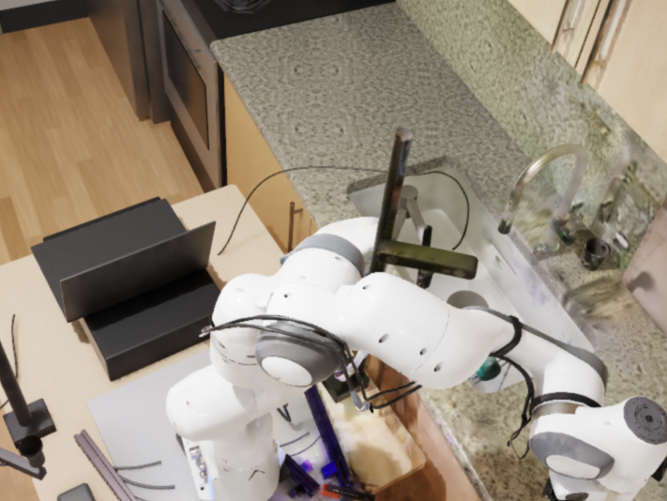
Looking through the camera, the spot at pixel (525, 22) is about 2.0 m away.
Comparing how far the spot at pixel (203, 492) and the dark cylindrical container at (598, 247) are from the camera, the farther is the dark cylindrical container at (598, 247).
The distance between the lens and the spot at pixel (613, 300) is 1.9 m.
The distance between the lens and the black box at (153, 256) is 1.7 m.
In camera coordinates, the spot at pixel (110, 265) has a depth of 1.7 m.
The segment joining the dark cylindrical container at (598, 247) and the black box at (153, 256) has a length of 1.0 m.
